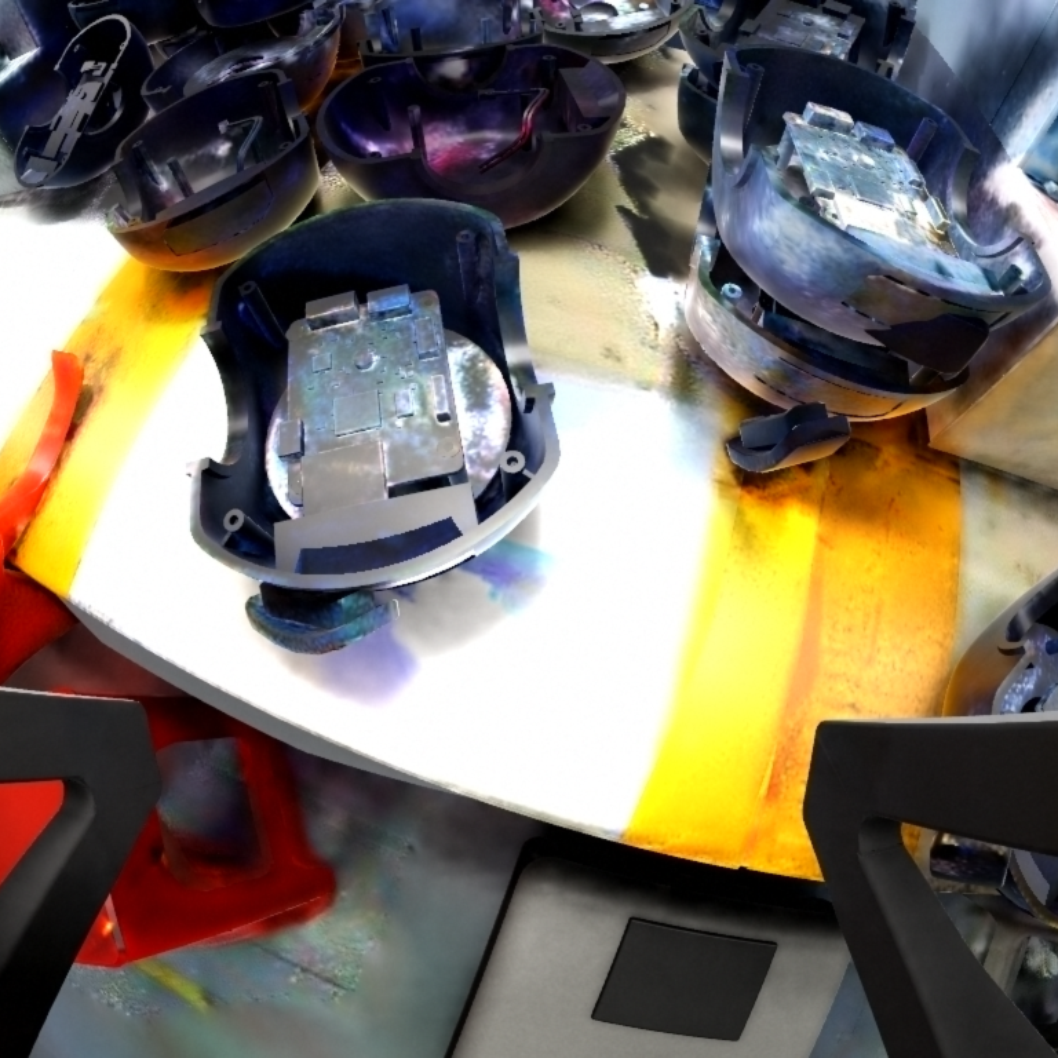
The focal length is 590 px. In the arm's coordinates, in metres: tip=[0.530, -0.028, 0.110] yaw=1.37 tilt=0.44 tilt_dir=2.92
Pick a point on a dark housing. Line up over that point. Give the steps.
Dark housing: pixel (460, 143)
Where the gripper would land: (496, 759)
Offset right in the image ~ -0.025 m
Offset up in the image ~ 0.223 m
Image right, in the arm's axes = (cos(yaw), sin(yaw)) = (cos(1.37), sin(1.37)) = (0.199, 0.980)
Image up, in the arm's axes = (-sin(yaw), cos(yaw)) = (-0.980, 0.199)
Move = offset right * image right + offset up * image up = -0.025 * (0.199, 0.980) + 0.223 * (-0.980, 0.199) = (-0.224, 0.020) m
Target = tip + move = (0.530, -0.028) + (-0.224, 0.020) = (0.306, -0.008) m
Length of the move = sqrt((-0.224)**2 + 0.020**2) = 0.225 m
Lined up before moving (within 0.02 m)? 0.225 >= 0.02, so no
